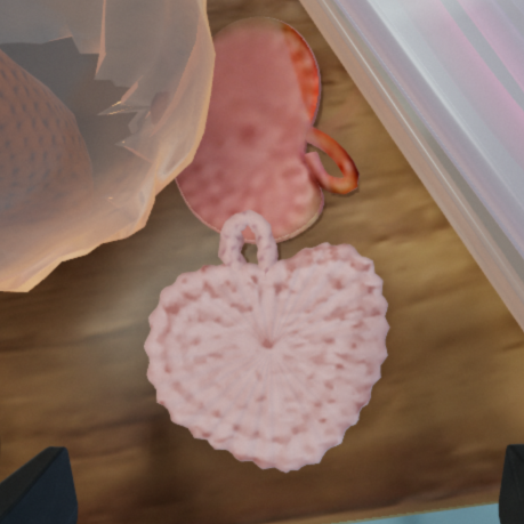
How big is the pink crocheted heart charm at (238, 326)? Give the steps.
Real span ≈ 4.7 cm
Endpoints: (163, 290), (370, 389)
Apparent span = √((370 − 163)² + (389 − 290)²) = 229 px
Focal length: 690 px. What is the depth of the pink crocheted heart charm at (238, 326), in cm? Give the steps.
Depth = focal length × real span ÷ apparent span = 690 × 4.7 ÷ 229 = 14.2 cm
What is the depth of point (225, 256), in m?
0.15
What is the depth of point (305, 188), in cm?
14.7
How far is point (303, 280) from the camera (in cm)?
14.3
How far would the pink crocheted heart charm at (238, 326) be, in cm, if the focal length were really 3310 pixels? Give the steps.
Depth = focal length × real span ÷ apparent span = 3310 × 4.7 ÷ 229 = 67.9 cm
